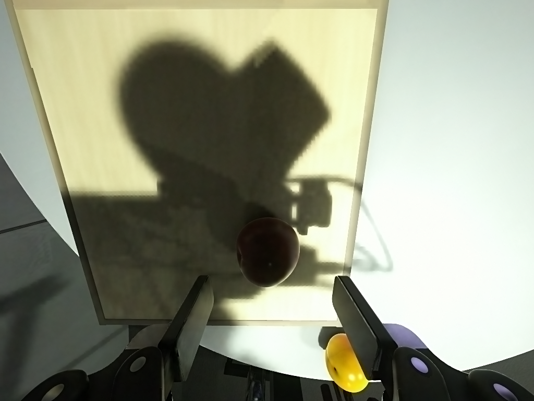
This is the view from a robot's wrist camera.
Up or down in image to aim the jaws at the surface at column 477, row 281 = down
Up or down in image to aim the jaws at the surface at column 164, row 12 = up
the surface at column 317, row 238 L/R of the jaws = right
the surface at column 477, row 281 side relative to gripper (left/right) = right
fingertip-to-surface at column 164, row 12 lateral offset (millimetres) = left 79
